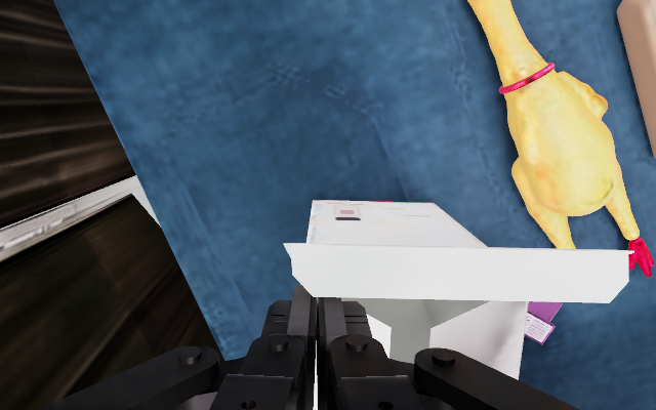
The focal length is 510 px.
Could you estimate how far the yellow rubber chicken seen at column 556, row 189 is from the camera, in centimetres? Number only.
36.9

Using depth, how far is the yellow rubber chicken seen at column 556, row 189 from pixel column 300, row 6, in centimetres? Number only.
23.5

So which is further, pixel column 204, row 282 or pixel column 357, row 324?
pixel column 204, row 282

